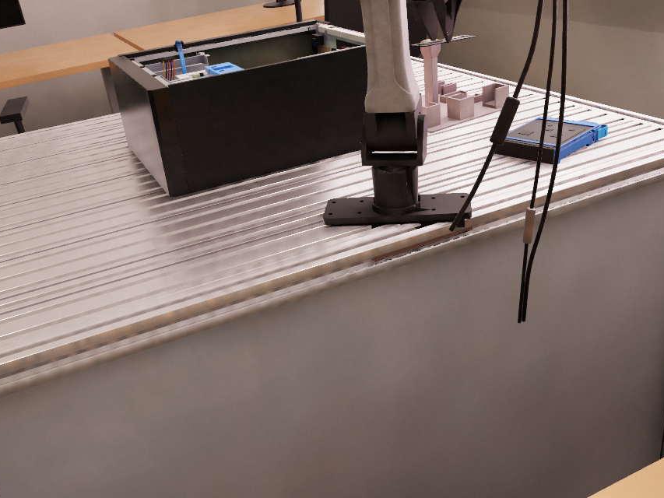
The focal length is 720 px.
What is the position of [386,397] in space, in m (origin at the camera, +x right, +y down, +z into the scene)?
(0.079, 0.215, 1.040)

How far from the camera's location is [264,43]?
147.4cm

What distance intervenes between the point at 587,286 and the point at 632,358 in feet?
0.718

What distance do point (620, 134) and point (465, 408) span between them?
523mm

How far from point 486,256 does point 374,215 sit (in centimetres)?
18.1

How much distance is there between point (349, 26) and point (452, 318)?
1.840 m

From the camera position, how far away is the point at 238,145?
3.786ft

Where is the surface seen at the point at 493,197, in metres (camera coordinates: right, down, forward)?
(0.228, -0.073, 1.019)

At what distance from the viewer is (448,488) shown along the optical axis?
1178 millimetres

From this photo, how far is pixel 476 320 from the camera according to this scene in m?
1.065

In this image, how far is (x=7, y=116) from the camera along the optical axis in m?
2.354

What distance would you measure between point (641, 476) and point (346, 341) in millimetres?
430

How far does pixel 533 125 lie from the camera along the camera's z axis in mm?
1200

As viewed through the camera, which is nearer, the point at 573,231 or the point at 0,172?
the point at 573,231

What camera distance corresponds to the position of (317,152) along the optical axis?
4.007 ft

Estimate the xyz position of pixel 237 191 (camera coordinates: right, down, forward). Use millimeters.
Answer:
(-151, -91, 1136)

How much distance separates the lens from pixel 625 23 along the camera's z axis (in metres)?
2.715

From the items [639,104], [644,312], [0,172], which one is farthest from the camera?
[639,104]

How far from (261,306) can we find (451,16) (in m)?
0.580

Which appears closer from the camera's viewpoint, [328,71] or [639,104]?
[328,71]

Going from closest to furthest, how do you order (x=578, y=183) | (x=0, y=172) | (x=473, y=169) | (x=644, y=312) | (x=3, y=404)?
(x=3, y=404) → (x=578, y=183) → (x=473, y=169) → (x=644, y=312) → (x=0, y=172)

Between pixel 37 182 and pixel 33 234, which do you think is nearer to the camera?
pixel 33 234

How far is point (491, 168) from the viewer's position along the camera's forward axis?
3.676 feet
